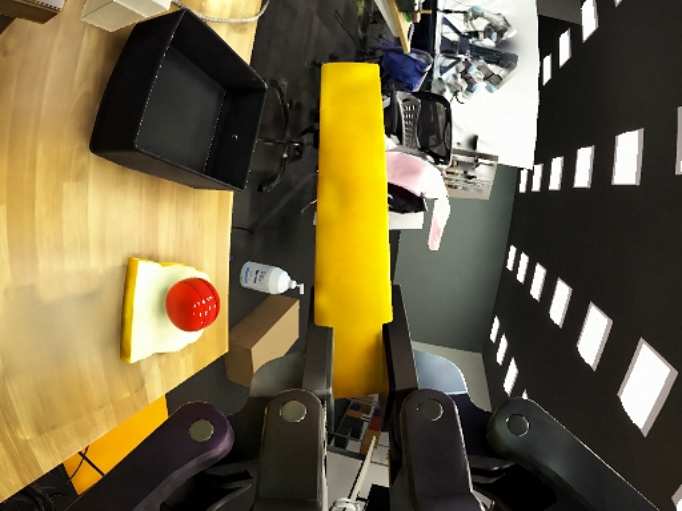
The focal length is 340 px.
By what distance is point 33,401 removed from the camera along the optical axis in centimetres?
18.8

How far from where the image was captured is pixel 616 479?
1.65 inches

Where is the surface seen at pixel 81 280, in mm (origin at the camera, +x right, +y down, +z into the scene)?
(-229, 22, 241)

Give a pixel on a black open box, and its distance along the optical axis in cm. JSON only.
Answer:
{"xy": [191, 128], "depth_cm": 33.6}

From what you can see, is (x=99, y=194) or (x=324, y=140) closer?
(x=324, y=140)

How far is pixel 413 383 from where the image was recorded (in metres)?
0.071

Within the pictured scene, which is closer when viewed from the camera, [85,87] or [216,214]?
[85,87]

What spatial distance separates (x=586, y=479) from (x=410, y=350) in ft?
0.167

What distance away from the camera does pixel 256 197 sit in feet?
6.088

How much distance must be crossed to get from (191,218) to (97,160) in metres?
0.151

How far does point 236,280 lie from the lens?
179.9cm

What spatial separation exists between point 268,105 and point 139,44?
170.2 centimetres

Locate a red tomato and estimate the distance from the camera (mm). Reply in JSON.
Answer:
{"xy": [204, 290], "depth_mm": 328}

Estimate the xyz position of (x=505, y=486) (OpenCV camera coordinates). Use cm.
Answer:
(4.1, 5.7, 6.4)

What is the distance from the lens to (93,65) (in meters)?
0.203

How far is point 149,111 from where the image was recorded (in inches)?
10.78

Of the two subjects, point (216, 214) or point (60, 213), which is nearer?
point (60, 213)

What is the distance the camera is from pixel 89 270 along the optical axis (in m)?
0.249

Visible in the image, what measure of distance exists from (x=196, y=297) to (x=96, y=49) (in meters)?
0.254
